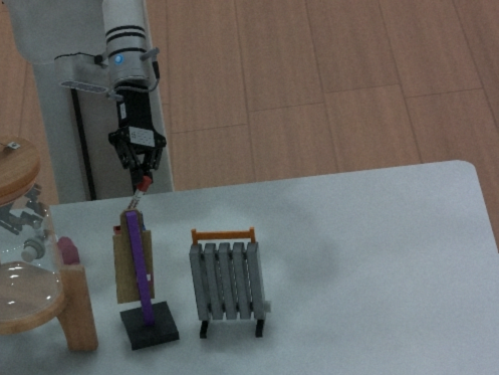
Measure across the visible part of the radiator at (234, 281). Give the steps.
True size ≈ 9.9 cm
Opposite edges: (193, 288), (262, 278)
Size in pixels = √((262 - 193)² + (288 - 278)²) = 70 px
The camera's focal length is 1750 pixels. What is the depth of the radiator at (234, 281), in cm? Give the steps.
Depth = focal length · true size / size in pixels = 1750 · 9.9 / 70 = 247.5 cm
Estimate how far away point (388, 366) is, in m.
2.376
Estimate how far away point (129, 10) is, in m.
2.504
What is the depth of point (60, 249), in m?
2.681
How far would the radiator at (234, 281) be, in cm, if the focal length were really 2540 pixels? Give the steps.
Depth = focal length · true size / size in pixels = 2540 · 9.9 / 70 = 359.2 cm
